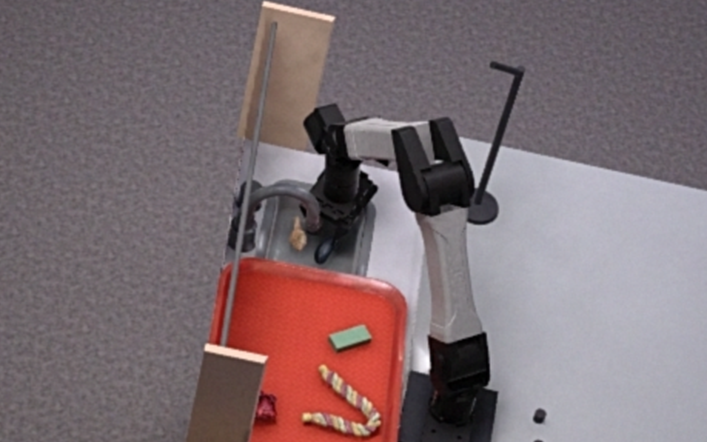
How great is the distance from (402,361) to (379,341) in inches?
2.32

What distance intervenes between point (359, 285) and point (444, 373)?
303 mm

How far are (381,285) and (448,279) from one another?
0.300 m

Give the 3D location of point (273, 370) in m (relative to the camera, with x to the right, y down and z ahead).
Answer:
(-0.122, 0.227, 3.117)

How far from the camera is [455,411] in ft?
10.014

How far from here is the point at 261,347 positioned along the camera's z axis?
3.143 metres

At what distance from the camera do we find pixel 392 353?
317.9 centimetres

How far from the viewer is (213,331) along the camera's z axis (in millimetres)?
3128

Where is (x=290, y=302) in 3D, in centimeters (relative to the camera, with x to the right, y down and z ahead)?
(-9.9, 12.8, 321.3)

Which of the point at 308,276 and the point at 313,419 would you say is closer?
the point at 313,419

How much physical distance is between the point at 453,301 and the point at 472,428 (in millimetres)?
235

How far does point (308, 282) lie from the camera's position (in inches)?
127.83

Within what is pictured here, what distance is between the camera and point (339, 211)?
3.288 meters

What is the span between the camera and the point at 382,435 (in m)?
3.072

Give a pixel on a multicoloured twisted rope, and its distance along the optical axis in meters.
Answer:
(364,431), 3.051 meters

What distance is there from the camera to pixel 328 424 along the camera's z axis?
305.1cm

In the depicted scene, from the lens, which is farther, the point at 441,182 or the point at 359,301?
the point at 359,301
